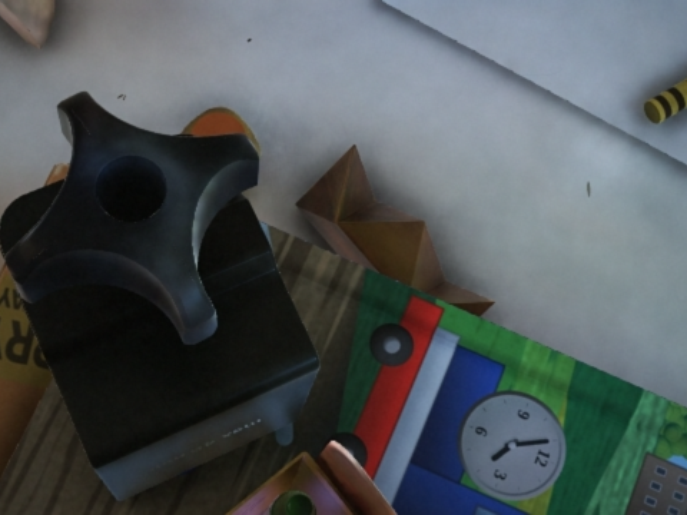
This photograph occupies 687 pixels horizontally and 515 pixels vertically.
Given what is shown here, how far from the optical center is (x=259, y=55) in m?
0.394

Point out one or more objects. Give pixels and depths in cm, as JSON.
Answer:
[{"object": "black clamp mount", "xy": [145, 273], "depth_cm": 18.8}]

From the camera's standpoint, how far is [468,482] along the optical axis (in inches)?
11.74

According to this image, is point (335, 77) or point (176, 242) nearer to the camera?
point (176, 242)

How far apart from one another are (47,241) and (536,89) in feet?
0.808

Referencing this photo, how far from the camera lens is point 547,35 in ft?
1.325

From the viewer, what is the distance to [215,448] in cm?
27.5

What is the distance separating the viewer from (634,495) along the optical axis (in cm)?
30.1

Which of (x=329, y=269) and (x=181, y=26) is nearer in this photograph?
(x=329, y=269)

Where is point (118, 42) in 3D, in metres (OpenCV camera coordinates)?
(-0.072, -0.069, 0.390)

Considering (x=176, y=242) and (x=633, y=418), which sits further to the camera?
(x=633, y=418)

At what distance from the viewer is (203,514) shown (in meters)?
0.290

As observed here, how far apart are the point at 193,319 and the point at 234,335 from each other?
0.043m

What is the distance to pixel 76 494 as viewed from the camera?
288 millimetres

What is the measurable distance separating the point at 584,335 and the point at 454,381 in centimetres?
8.7

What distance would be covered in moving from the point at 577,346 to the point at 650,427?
7.1 cm

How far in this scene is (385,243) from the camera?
35.7 centimetres

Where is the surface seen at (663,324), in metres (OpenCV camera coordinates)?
(0.099, 0.021, 0.382)
